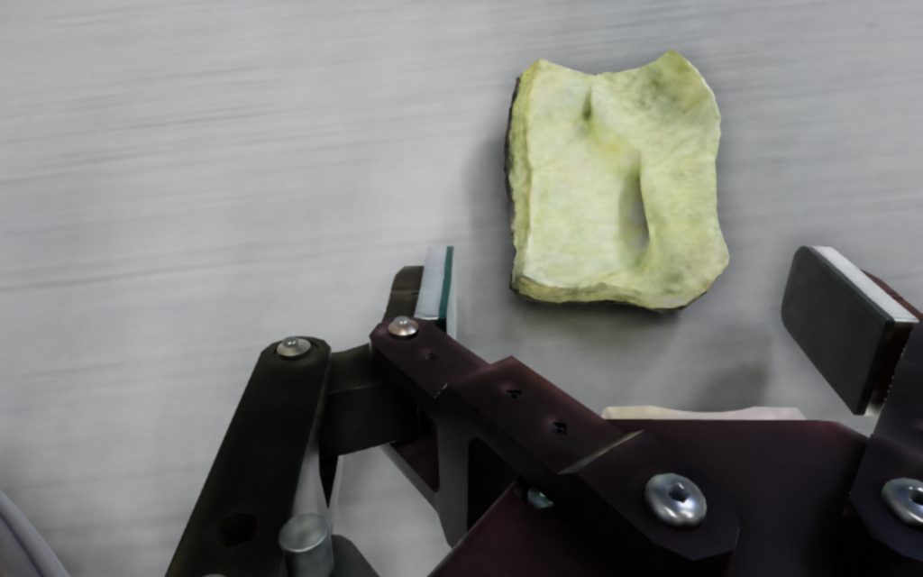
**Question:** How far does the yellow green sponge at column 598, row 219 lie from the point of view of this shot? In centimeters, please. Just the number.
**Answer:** 16.4

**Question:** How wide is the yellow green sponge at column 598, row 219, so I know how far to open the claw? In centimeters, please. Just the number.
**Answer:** 5.2

